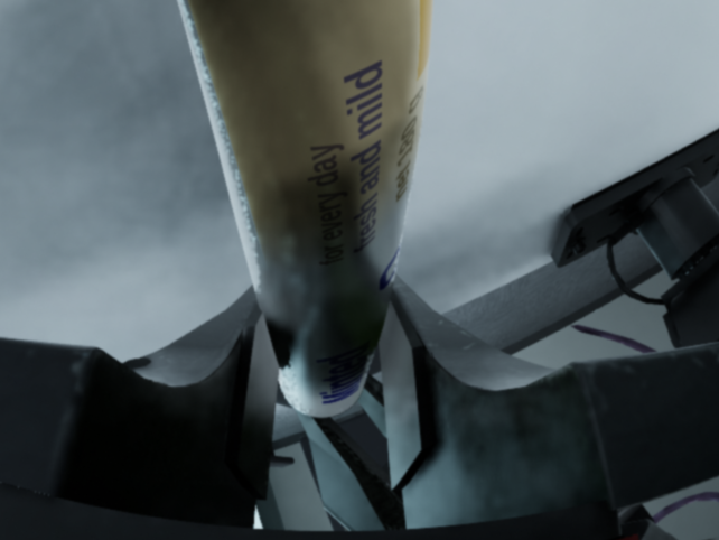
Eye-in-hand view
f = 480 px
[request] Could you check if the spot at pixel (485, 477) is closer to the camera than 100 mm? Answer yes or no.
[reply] yes
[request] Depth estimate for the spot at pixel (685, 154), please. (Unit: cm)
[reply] approx. 30.1 cm
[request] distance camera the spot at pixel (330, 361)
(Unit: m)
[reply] approx. 0.117 m
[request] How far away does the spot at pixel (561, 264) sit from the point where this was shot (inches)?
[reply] approx. 13.9 in
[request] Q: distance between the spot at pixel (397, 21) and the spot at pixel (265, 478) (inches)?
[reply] approx. 4.3 in
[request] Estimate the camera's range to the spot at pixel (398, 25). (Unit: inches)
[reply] approx. 1.7 in
